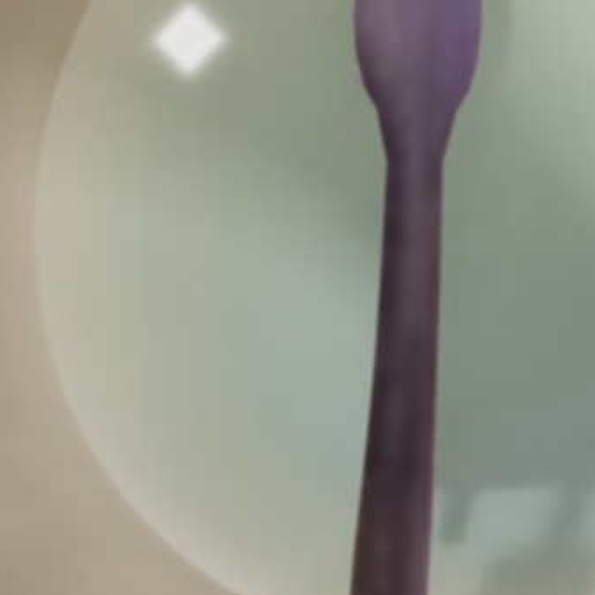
The distance between the lens and the purple utensil at (x=422, y=18) is 6 cm.
Looking through the camera, the spot at pixel (x=9, y=560) is about 13 cm away.
The distance between the lens and the spot at pixel (x=463, y=0) is 6 cm.
Measured in 3D, the distance from the spot at pixel (x=410, y=500) to the purple utensil at (x=422, y=18) is 7 cm.
Between the spot at pixel (x=52, y=364) and the spot at pixel (x=398, y=555), the one lying at greater depth is the spot at pixel (x=52, y=364).
